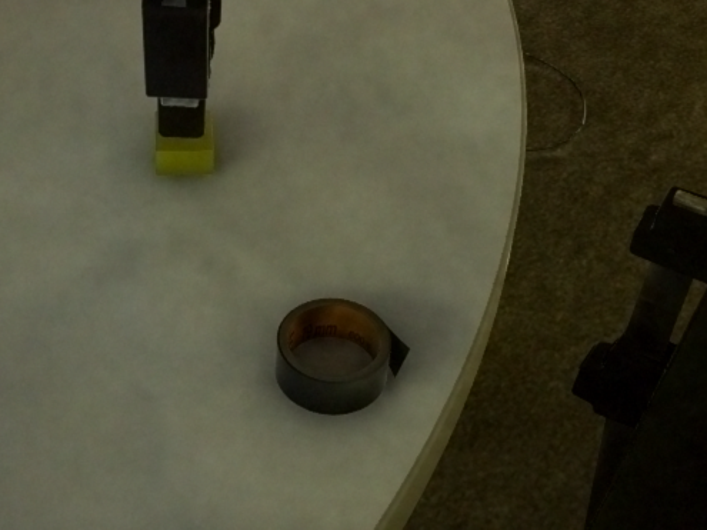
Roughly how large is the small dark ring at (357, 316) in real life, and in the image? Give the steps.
Physical size ≈ 5.2 cm
Edge pixels: (289, 312), (375, 399)
Size in pixels = √((375 − 289)² + (399 − 312)²) = 122 px
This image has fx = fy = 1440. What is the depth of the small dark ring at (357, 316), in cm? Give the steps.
Distance = focal length × physical size / size in pixels = 1440 × 5.2 / 122 = 61.4 cm
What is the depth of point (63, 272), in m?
0.66
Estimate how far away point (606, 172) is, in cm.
186.2
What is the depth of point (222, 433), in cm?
59.3
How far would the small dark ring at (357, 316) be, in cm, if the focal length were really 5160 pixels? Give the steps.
Distance = focal length × physical size / size in pixels = 5160 × 5.2 / 122 = 219.9 cm
